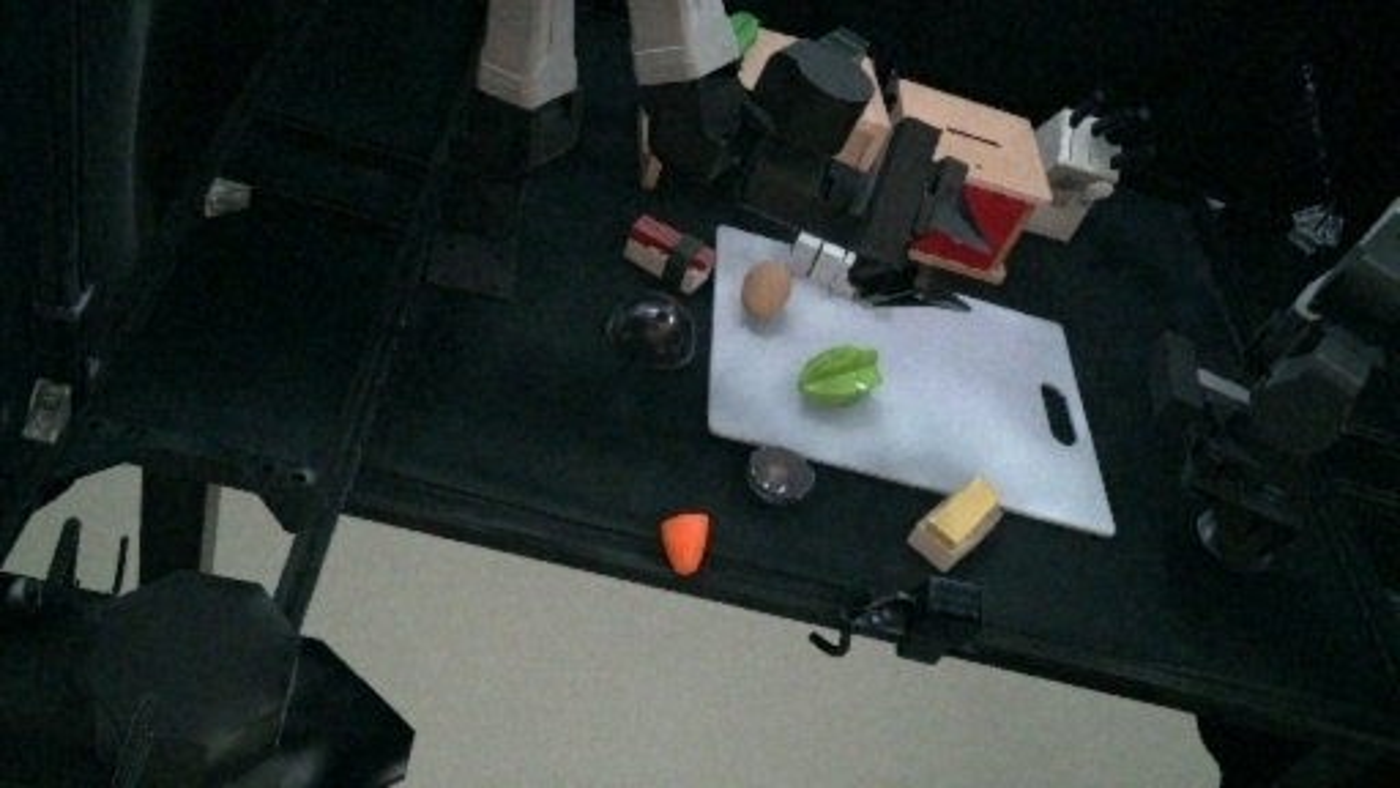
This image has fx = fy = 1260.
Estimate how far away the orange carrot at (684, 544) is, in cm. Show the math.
Physical span ≈ 4.1 cm
Edges: (684, 514), (684, 573)
Apparent span = 573 − 514 = 59 px
Depth = focal length × physical span / apparent span = 1260 × 4.1 / 59 = 87.6 cm
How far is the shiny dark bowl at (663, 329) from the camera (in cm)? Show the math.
Physical span ≈ 7.0 cm
Edges: (607, 329), (693, 329)
Apparent span = 693 − 607 = 86 px
Depth = focal length × physical span / apparent span = 1260 × 7.0 / 86 = 102.6 cm
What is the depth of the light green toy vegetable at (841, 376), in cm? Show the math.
Physical span ≈ 7.0 cm
Edges: (798, 376), (879, 376)
Apparent span = 879 − 798 = 81 px
Depth = focal length × physical span / apparent span = 1260 × 7.0 / 81 = 108.9 cm
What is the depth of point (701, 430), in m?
0.985
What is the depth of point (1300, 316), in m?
1.117
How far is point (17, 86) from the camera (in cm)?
65.4
